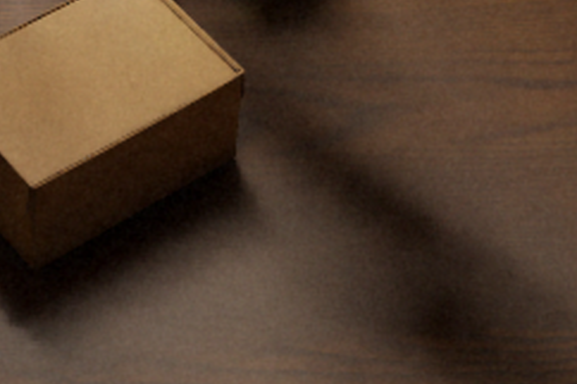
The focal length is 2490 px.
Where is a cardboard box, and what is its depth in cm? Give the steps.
Position in the image: (89, 106)
Edges: (34, 16), (143, 208)
Apparent size = √((143 - 34)² + (208 - 16)²) = 221 px
True size ≈ 16.7 cm
Depth = focal length × true size / apparent size = 2490 × 16.7 / 221 = 188.2 cm
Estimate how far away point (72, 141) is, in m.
1.81
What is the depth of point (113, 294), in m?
1.83
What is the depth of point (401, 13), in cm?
204.4
